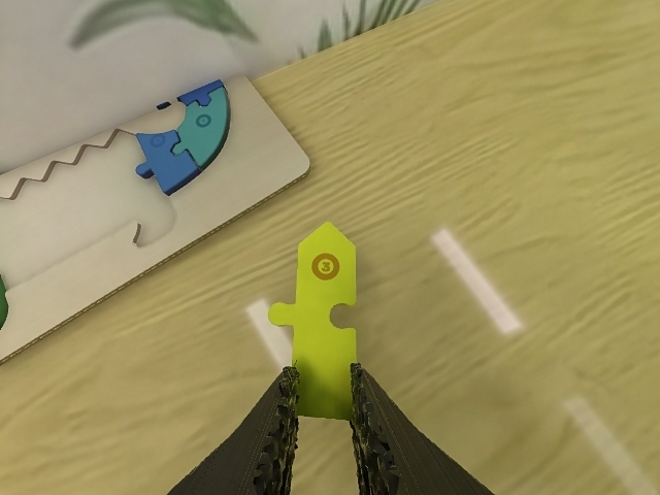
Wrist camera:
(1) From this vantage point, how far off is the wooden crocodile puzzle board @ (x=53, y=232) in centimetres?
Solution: about 17.2 cm
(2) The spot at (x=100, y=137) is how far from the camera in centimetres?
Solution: about 18.5 cm
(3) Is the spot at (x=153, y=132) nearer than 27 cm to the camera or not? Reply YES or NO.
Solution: YES
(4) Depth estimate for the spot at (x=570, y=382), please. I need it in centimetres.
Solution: about 14.1 cm
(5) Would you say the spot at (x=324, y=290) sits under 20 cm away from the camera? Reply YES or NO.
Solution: YES
